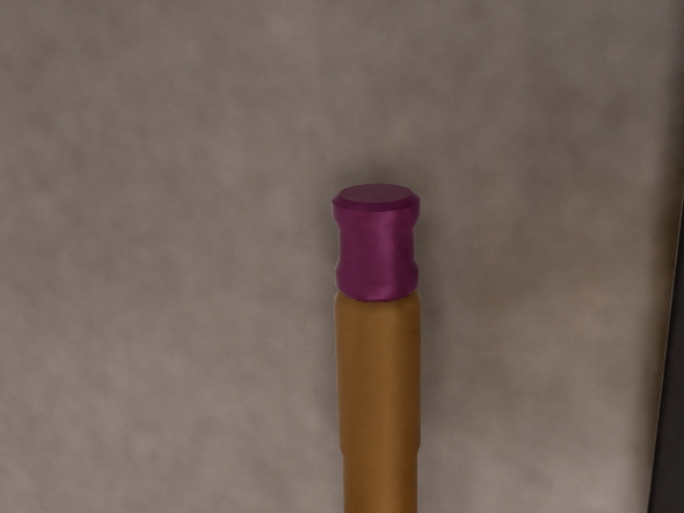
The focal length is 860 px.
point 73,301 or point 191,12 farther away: point 73,301
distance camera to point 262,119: 0.108 m
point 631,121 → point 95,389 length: 0.086 m
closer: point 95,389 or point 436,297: point 436,297
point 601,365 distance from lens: 0.102 m
